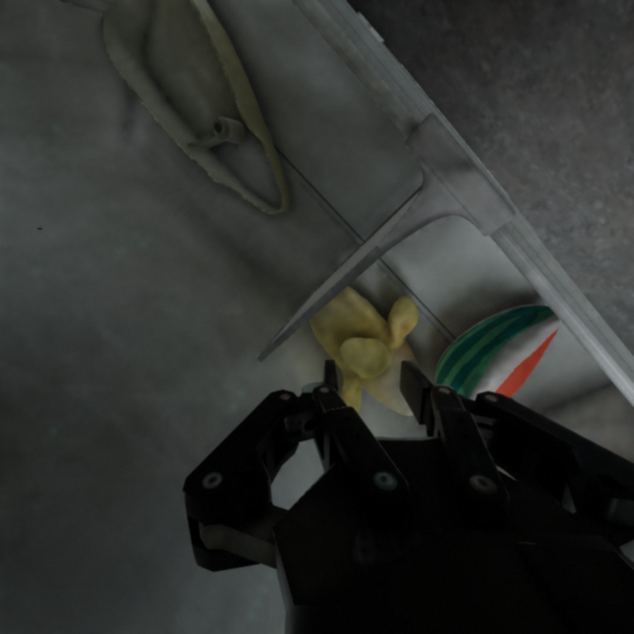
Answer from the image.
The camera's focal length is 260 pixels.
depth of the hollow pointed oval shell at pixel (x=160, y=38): 16.8 centimeters
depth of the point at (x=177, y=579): 12.6 centimeters
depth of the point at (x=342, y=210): 18.7 centimeters
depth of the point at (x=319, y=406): 11.0 centimeters
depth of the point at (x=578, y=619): 2.8 centimeters
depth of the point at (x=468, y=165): 7.5 centimeters
